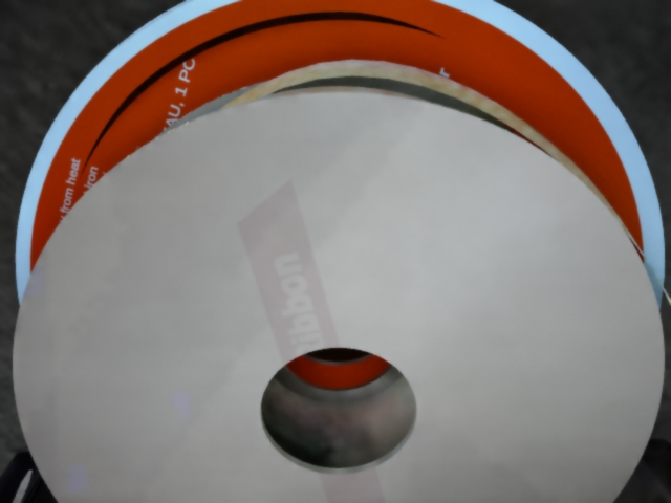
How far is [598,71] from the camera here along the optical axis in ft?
0.420

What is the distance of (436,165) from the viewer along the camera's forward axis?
67mm

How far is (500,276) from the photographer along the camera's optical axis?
0.237ft

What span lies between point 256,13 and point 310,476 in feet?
0.206

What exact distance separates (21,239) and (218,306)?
3.9 centimetres

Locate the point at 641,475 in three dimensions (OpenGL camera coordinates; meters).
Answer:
(0.045, -0.033, -0.091)

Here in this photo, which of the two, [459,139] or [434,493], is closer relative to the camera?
[459,139]

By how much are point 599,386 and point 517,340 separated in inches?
0.51

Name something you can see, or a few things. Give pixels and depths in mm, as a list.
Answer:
- white ribbon spool (232, 218): 69 mm

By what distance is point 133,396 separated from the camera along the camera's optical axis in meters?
0.079

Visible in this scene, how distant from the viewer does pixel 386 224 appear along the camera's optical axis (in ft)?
0.229

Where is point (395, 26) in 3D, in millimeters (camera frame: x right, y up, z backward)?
(8, 30, -83)

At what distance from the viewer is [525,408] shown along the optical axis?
0.080 metres

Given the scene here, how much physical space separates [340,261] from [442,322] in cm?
1.5

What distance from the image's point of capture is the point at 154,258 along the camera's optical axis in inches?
2.81

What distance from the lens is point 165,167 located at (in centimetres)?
6.7
